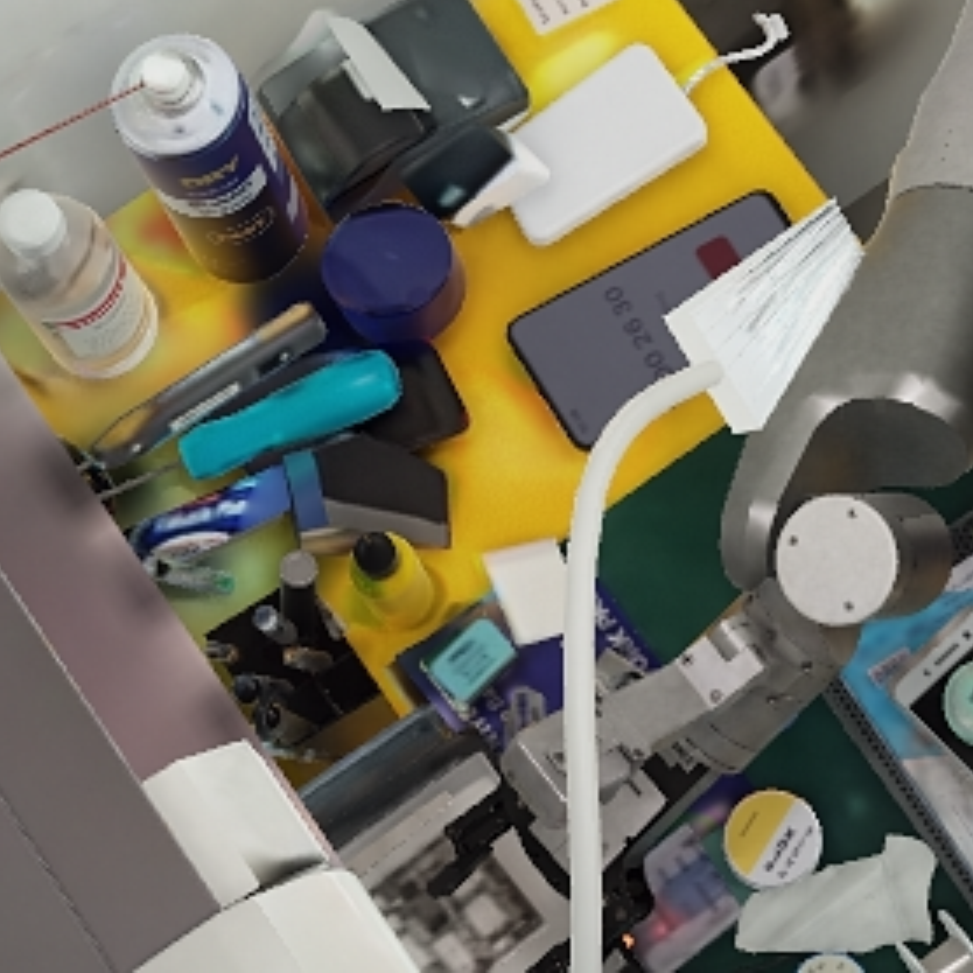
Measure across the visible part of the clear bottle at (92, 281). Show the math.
Actual size ≈ 6.0 cm
Edges: (28, 323), (128, 259)
Apparent size = √((128 - 28)² + (323 - 259)²) = 119 px
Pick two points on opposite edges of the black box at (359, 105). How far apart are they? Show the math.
Actual size ≈ 12.6 cm
Edges: (283, 150), (489, 29)
Apparent size = √((489 - 283)² + (150 - 29)²) = 239 px
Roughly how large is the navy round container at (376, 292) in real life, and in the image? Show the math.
Actual size ≈ 7.4 cm
Edges: (322, 273), (464, 273)
Apparent size = 464 - 322 = 142 px
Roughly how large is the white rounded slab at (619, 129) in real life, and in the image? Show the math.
Actual size ≈ 11.0 cm
Edges: (511, 209), (678, 87)
Apparent size = √((678 - 511)² + (209 - 87)²) = 207 px
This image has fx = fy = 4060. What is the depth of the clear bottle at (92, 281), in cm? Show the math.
Distance = focal length · actual size / apparent size = 4060 · 6.0 / 119 = 204.7 cm
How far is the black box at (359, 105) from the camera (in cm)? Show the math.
Distance = focal length · actual size / apparent size = 4060 · 12.6 / 239 = 214.0 cm
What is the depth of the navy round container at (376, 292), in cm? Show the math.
Distance = focal length · actual size / apparent size = 4060 · 7.4 / 142 = 211.6 cm
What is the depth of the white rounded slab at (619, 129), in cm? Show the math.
Distance = focal length · actual size / apparent size = 4060 · 11.0 / 207 = 215.7 cm
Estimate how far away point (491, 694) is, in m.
2.06
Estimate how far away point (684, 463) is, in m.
2.10
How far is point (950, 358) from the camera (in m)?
1.85
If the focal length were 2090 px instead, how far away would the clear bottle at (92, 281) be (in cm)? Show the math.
Distance = focal length · actual size / apparent size = 2090 · 6.0 / 119 = 105.4 cm
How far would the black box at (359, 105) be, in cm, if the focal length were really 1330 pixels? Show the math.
Distance = focal length · actual size / apparent size = 1330 · 12.6 / 239 = 70.1 cm
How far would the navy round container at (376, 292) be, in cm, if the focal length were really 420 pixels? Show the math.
Distance = focal length · actual size / apparent size = 420 · 7.4 / 142 = 21.9 cm
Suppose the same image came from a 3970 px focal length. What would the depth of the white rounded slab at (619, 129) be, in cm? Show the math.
Distance = focal length · actual size / apparent size = 3970 · 11.0 / 207 = 211.0 cm
